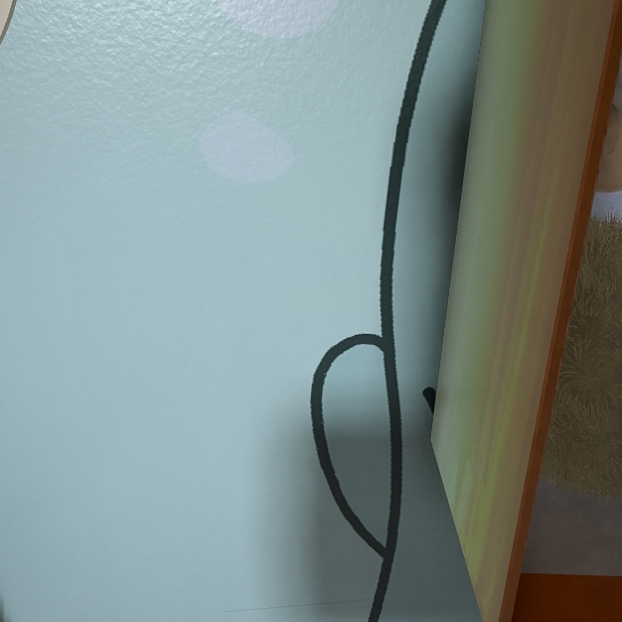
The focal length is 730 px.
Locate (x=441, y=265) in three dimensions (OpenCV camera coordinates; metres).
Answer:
(0.030, -0.011, 0.171)

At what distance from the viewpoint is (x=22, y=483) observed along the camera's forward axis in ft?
0.634

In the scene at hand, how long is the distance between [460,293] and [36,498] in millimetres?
124

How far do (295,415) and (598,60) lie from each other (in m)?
0.118

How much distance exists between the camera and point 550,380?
105 millimetres

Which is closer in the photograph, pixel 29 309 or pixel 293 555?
pixel 29 309

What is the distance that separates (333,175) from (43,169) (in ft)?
0.210

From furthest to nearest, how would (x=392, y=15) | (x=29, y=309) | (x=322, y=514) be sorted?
(x=322, y=514) > (x=29, y=309) > (x=392, y=15)

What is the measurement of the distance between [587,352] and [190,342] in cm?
9.2

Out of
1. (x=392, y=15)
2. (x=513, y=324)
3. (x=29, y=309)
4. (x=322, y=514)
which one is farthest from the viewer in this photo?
(x=322, y=514)

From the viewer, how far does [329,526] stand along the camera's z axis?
0.199 meters

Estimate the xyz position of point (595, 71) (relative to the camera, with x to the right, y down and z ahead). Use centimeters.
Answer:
(3.5, -3.0, 9.1)

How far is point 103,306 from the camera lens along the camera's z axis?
6.86 inches

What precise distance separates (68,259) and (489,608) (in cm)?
11.6

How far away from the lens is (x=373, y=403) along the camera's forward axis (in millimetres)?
185

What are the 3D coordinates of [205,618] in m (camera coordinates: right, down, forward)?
(-0.030, 0.088, 0.211)

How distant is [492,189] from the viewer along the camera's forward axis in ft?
0.450

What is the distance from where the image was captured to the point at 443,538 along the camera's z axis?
0.658 ft

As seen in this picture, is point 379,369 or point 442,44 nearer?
point 442,44

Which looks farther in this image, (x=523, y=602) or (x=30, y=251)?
(x=30, y=251)

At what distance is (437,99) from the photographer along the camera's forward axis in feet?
0.513

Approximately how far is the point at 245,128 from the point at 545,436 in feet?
0.298

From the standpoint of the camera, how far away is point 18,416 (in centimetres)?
18.6
